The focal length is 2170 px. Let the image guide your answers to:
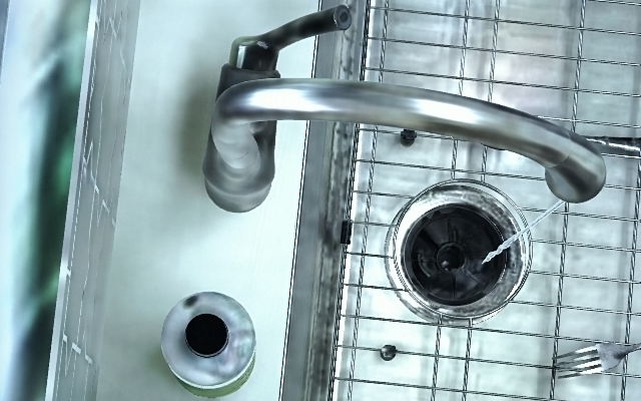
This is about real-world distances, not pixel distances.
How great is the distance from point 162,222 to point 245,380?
0.139m

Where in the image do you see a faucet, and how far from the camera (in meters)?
(256, 96), 1.287 meters

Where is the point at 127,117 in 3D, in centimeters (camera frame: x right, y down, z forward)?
(-14.5, -6.2, 163.3)

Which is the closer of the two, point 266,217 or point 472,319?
point 266,217

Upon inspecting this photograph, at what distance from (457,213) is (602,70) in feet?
0.585

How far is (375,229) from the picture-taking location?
1874 mm

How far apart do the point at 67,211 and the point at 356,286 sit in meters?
0.584

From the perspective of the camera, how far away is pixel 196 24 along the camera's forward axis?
164.4cm

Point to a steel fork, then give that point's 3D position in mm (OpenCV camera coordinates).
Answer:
(605, 352), at (241, 128, 1836)

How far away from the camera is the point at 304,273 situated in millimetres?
1742

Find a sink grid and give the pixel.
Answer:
(386, 352)

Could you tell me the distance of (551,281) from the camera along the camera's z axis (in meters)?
1.874

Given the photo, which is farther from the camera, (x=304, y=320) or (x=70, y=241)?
(x=304, y=320)

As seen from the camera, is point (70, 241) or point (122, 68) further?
point (122, 68)

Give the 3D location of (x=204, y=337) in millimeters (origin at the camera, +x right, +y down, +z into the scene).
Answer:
(-75, 88, 1403)

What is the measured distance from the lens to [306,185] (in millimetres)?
1677

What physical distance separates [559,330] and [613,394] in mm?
71

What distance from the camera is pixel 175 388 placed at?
160.5 centimetres

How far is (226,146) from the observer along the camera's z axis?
1.412m

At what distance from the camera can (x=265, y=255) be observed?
162.1 centimetres
